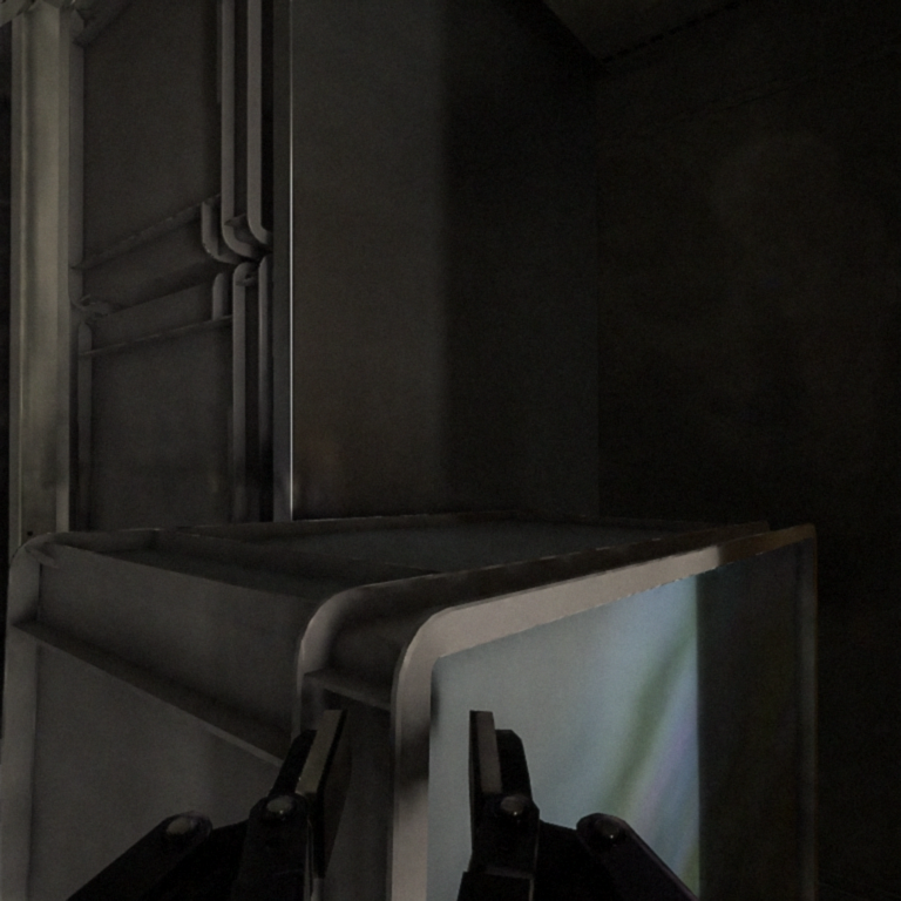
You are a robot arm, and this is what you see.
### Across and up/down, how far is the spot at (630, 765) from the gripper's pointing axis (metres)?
It's 0.100 metres right and 0.090 metres down in the gripper's frame.

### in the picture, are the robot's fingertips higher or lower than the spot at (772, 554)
The robot's fingertips are lower in the picture.

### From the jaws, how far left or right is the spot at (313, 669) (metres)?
Something like 0.030 metres left.

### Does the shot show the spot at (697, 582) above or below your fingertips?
The spot at (697, 582) appears above the fingertips in the shot.

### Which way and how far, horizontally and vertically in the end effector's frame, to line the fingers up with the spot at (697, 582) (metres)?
Aligning the claw with the spot at (697, 582) in the gripper frame takes 0.165 metres right and 0.027 metres down.

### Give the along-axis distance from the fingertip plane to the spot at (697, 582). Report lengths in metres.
Close to 0.214 metres.

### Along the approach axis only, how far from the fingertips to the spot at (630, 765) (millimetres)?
The spot at (630, 765) is 124 millimetres ahead.

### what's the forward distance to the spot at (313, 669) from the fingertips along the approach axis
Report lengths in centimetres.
1.8 centimetres forward.

